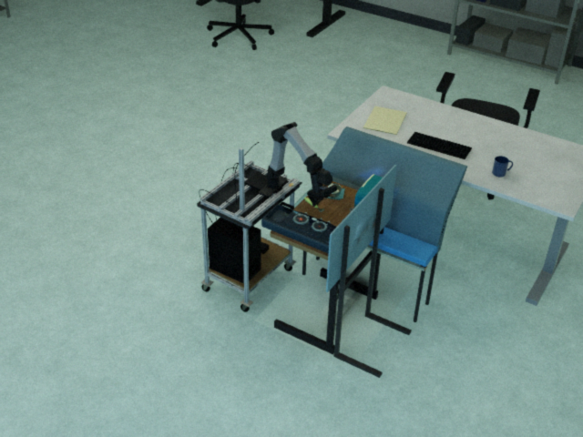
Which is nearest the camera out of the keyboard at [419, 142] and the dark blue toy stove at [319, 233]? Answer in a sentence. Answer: The dark blue toy stove is closer to the camera.
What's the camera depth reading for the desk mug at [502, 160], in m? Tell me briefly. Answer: Somewhere near 4.54 m.
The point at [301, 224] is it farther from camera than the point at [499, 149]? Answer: no
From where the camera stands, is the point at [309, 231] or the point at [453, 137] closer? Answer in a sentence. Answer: The point at [309, 231] is closer to the camera.
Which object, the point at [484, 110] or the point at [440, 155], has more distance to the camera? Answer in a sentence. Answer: The point at [484, 110] is farther.
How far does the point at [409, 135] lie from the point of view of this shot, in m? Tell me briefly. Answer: Somewhere near 4.86 m.
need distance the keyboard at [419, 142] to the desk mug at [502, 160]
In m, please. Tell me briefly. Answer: roughly 0.50 m
